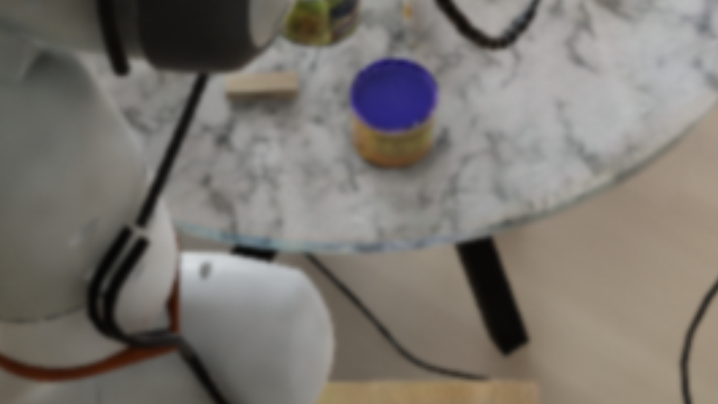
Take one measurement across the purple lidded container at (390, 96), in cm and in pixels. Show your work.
True span ≈ 8.6 cm
Edges: (350, 96), (438, 96)
Span in the image = 438 − 350 = 88 px
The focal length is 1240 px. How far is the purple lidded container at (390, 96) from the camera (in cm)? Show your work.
Distance from the camera = focal length × true span ÷ span in the image = 1240 × 8.6 ÷ 88 = 121.2 cm
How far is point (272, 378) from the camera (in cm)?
69.9
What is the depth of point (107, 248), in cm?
52.8
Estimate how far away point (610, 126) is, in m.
1.277
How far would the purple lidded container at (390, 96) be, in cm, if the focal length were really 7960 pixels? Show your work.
Distance from the camera = focal length × true span ÷ span in the image = 7960 × 8.6 ÷ 88 = 777.9 cm
